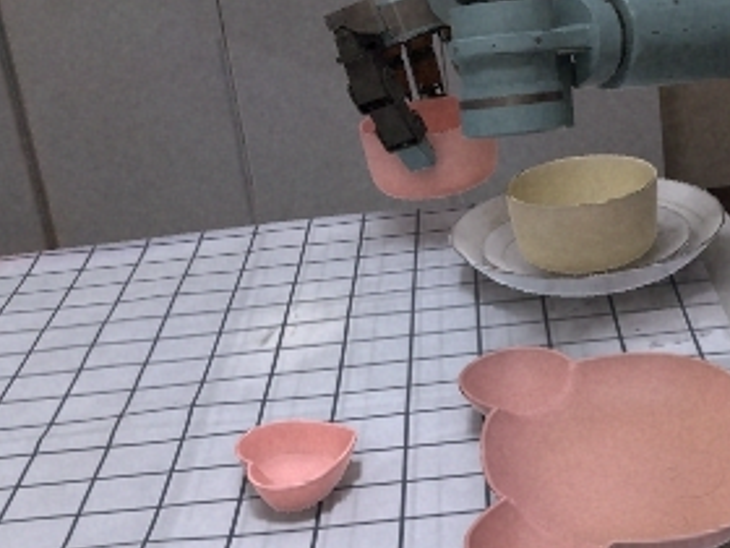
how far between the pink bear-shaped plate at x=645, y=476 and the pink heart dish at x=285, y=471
204 millimeters
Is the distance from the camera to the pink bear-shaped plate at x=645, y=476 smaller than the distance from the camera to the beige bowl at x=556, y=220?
yes
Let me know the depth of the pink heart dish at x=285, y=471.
792 millimeters
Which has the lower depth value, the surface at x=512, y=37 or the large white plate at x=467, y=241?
the surface at x=512, y=37
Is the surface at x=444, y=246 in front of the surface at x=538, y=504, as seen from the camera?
no
